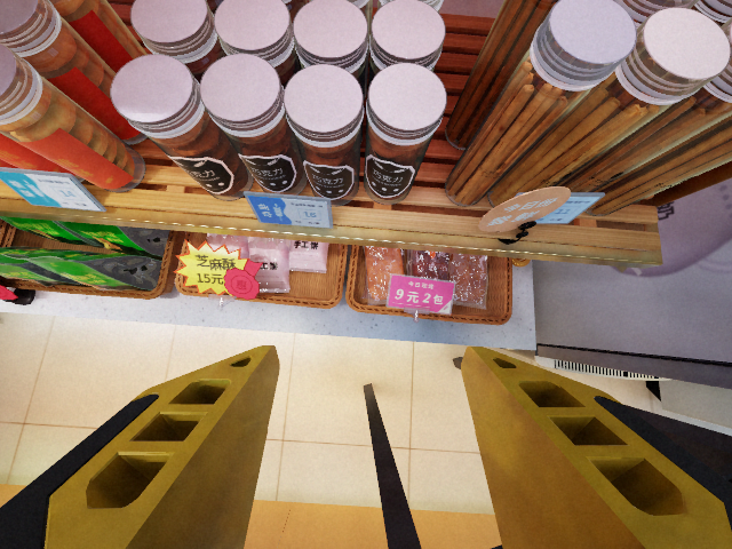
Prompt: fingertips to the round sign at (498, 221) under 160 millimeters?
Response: no

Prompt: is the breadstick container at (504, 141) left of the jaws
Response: no

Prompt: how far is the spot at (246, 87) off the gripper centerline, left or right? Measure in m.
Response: Roughly 0.097 meters to the left for the spot at (246, 87).

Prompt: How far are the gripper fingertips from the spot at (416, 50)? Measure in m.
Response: About 0.262 meters straight-line.

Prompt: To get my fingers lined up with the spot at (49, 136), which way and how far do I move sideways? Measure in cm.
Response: Estimate: 29.7 centimeters to the left.

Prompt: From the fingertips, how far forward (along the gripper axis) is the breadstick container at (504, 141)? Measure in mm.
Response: 196 millimeters more.

